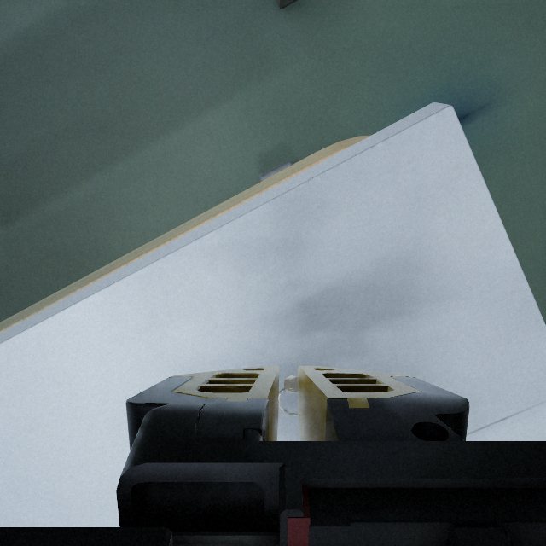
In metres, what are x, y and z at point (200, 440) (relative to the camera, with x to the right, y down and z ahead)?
(-0.011, 0.024, 0.082)

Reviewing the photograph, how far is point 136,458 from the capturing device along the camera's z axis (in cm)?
7.9

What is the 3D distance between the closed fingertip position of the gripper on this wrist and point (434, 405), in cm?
7.1

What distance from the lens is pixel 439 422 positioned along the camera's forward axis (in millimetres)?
95

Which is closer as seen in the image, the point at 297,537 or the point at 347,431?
the point at 297,537

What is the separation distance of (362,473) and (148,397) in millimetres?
45

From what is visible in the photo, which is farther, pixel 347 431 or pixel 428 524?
pixel 347 431

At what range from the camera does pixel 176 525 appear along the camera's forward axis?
8.3 cm

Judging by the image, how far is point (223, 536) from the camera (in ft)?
0.242

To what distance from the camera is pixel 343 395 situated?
0.106 meters

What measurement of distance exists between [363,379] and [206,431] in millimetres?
55

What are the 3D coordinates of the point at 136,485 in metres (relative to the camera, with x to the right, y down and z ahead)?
(-0.019, 0.030, 0.081)

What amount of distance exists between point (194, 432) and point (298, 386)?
0.080m

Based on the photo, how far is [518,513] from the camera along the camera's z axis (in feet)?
0.229

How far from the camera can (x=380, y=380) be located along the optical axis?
129 mm

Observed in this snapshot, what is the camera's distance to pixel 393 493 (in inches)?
2.89

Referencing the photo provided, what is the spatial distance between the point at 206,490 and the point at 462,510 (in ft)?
0.114

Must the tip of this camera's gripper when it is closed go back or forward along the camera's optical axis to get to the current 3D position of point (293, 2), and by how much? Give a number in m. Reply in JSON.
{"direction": "forward", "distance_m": 0.550}

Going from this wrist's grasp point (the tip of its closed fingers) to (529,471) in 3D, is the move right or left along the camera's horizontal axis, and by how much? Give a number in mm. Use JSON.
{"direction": "right", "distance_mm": 30}

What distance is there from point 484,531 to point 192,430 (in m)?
0.041

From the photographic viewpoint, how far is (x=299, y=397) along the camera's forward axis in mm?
159

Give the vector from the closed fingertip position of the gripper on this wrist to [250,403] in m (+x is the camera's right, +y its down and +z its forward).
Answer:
(-0.008, -0.011, -0.069)

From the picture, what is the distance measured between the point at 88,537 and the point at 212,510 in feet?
0.069

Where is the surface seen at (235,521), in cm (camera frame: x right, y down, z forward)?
(-0.6, 3.6, 8.3)

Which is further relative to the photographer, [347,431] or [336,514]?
[347,431]
